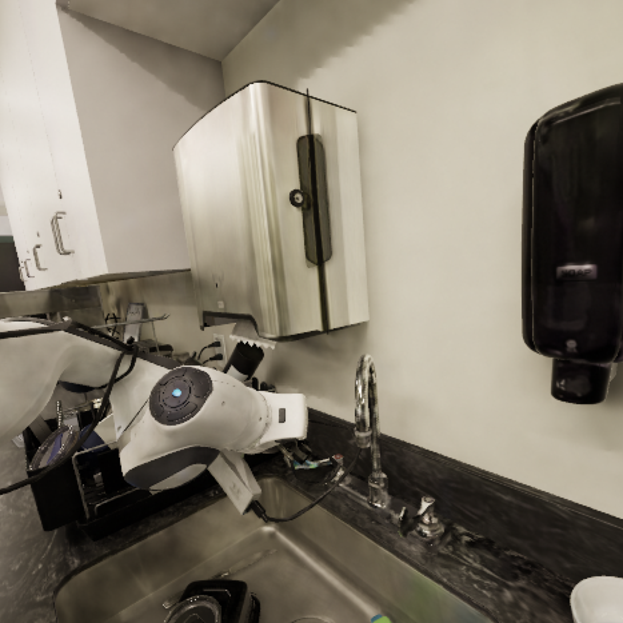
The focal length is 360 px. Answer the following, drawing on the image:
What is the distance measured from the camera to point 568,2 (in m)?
0.395

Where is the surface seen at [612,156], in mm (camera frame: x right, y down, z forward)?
(250, -126, 292)

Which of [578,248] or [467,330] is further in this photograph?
[467,330]

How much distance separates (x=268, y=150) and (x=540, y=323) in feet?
1.363

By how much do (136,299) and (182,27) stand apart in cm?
132.1

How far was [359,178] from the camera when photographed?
64.3cm

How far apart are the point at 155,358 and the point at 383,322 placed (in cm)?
37.8

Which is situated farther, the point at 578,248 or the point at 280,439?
the point at 280,439

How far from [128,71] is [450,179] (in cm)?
71.3

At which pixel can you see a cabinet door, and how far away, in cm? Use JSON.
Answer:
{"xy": [82, 250], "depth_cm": 95.9}

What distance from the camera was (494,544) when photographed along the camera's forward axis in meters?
0.498

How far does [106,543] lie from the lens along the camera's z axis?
0.603m

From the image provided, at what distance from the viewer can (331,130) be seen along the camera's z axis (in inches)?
23.57

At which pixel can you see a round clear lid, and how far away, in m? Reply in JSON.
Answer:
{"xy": [196, 619], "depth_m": 0.524}

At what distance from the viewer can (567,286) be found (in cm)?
32.5

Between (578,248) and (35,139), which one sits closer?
(578,248)

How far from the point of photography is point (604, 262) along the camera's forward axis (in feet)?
0.991

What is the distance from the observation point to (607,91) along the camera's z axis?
0.969 feet

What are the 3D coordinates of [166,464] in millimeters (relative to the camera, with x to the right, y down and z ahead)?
(-166, 179, 408)
